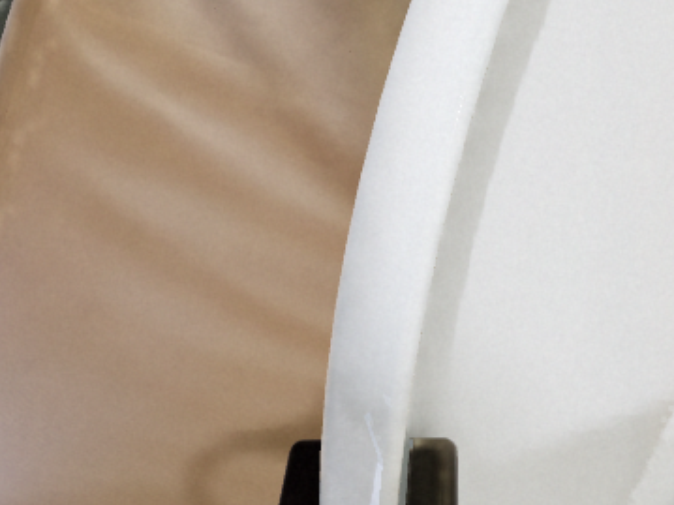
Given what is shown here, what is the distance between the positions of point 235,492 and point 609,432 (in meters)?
0.213

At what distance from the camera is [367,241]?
0.305ft

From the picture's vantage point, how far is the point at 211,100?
287 millimetres

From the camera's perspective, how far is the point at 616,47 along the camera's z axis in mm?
142

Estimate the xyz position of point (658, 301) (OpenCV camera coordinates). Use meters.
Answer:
(0.077, 0.012, 0.198)

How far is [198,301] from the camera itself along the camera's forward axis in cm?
32.1

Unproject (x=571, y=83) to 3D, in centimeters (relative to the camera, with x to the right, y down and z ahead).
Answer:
(3.8, -2.7, 13.3)

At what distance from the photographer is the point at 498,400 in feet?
0.473

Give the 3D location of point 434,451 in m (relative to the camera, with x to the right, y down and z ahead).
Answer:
(0.014, 0.028, 0.120)

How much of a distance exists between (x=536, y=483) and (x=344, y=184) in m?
0.149

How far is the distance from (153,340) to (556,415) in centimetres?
19.9

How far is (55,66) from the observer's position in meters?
0.299

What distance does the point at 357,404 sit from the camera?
96mm

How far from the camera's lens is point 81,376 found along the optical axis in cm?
34.5

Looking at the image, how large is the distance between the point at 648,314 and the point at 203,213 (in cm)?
16.5

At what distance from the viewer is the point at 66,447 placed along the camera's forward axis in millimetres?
367

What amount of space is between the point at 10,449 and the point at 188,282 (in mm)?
119
